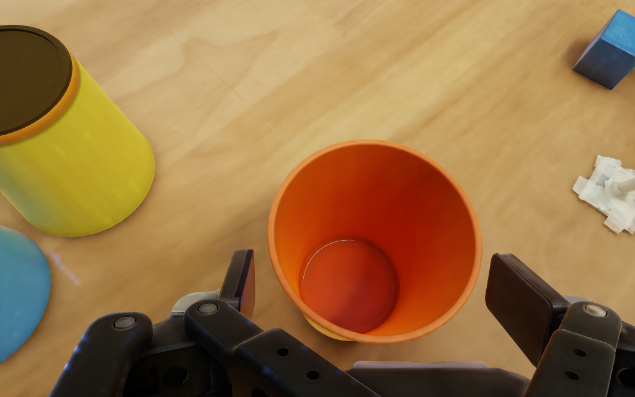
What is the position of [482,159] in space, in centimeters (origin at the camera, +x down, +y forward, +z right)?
(-2.5, 27.0, 10.3)

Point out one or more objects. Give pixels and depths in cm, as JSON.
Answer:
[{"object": "taped upright stick", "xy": [610, 199], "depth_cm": 25.9}, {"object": "orange cup", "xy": [382, 237], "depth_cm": 22.8}, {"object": "blue cube", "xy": [599, 62], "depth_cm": 28.9}]

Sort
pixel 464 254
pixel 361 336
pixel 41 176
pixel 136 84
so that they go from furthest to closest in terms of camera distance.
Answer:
pixel 136 84 > pixel 41 176 > pixel 464 254 > pixel 361 336

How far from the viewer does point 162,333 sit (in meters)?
0.107

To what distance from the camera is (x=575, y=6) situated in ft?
1.090

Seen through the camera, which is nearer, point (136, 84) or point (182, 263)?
point (182, 263)

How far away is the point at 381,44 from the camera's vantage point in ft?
1.001

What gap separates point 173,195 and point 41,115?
89mm

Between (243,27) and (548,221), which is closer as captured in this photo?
(548,221)

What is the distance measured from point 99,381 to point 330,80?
0.793 ft

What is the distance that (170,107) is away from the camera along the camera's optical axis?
27.4cm

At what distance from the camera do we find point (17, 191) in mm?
196

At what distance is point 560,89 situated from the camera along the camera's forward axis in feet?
0.974

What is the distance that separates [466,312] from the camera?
0.229 m

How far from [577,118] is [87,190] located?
29.9 centimetres

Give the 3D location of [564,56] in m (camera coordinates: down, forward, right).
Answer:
(-0.102, 0.310, 0.177)

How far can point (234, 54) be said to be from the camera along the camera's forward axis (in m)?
0.294

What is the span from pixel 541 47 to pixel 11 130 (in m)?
0.326
